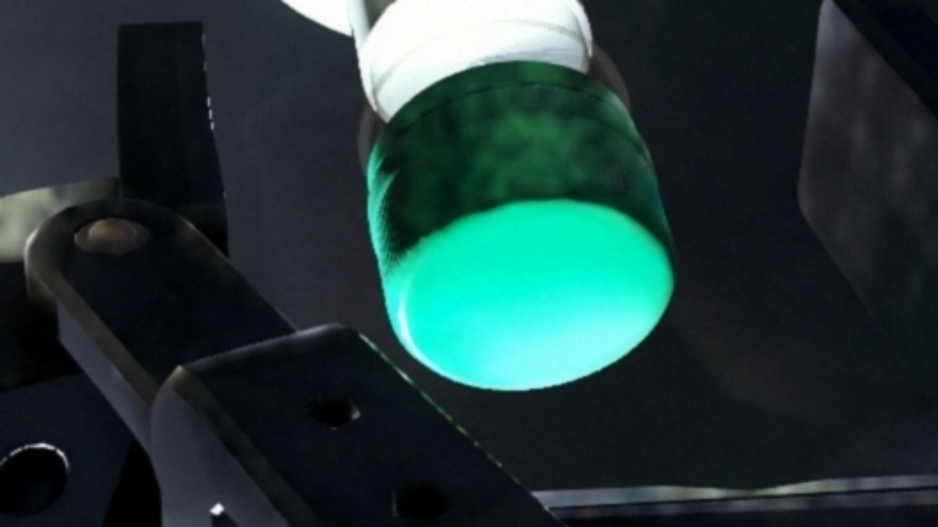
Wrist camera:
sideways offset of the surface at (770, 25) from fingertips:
Right by 85 mm
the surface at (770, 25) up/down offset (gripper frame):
Down by 64 mm
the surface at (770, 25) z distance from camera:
352 mm
